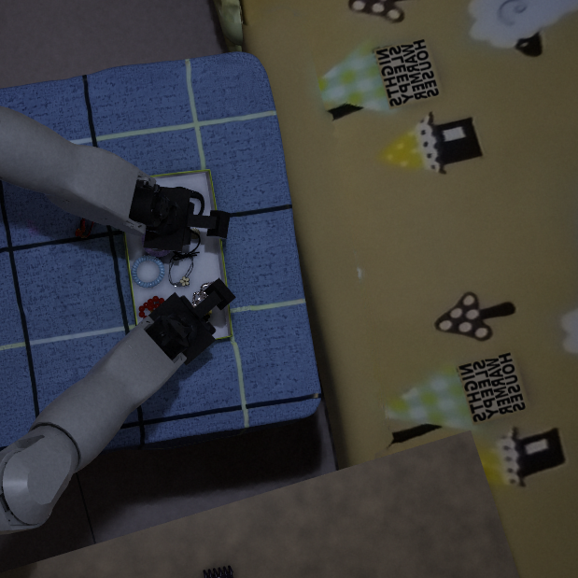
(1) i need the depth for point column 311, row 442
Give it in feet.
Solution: The distance between the camera and point column 311, row 442 comes out to 16.2 ft.
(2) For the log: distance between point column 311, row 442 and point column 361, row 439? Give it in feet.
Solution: Straight-line distance, point column 311, row 442 to point column 361, row 439: 1.4 ft.
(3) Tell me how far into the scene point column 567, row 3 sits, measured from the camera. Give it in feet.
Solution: In camera coordinates, point column 567, row 3 has a depth of 15.2 ft.
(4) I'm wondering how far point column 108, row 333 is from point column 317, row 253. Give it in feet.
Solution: The distance from point column 317, row 253 to point column 108, row 333 is 1.3 ft.
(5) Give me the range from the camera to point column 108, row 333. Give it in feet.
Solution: The camera sees point column 108, row 333 at a depth of 14.6 ft.
